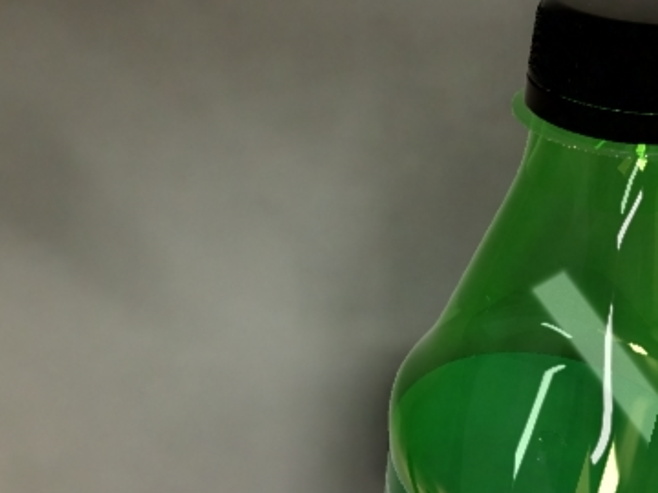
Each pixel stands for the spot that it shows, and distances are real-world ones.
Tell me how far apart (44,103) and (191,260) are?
44 millimetres

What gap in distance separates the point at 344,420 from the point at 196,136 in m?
0.08

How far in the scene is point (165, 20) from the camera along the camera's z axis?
0.16 metres

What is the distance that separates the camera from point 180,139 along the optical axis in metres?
0.17

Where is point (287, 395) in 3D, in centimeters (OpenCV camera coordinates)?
(-1.0, 3.5, 20.3)

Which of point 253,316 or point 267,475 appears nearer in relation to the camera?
point 253,316

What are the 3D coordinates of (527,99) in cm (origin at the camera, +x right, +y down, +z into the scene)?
(3.0, -2.2, 13.0)

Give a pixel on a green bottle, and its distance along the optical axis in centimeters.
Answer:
(503, 415), 13.8 centimeters

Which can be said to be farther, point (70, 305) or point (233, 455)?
point (233, 455)

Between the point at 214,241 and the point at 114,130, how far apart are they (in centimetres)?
3.1

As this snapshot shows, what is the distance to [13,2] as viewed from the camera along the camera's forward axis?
15.8 cm

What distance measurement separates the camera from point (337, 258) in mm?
184

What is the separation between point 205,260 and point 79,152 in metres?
0.03

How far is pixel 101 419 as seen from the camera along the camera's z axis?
0.21m

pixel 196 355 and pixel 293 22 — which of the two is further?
pixel 196 355

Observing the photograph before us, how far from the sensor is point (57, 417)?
0.683 feet

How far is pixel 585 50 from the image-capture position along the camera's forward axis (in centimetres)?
11.7

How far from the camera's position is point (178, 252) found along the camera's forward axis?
0.604ft
